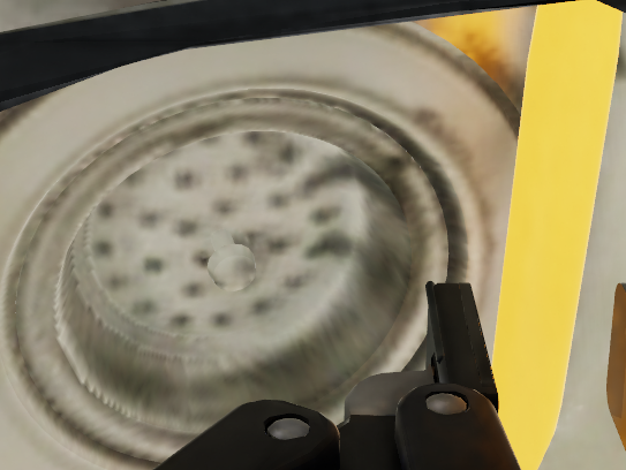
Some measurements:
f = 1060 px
What is the depth value of the spot at (565, 332), in metres?
0.18 m.

Say the depth of the spot at (340, 339). (in metres)
0.21 m.

Estimate how far from the lens the spot at (387, 221) is. (in metres)
0.20 m.

In this photo, does the spot at (462, 355) lie less than 0.34 m from the point the shot was taken from? Answer yes or no.
Yes.

The spot at (168, 430) and the spot at (167, 46): which is further from the camera?
The spot at (168, 430).

What distance separates the spot at (168, 430) from the spot at (340, 339), in metres?
0.04 m.

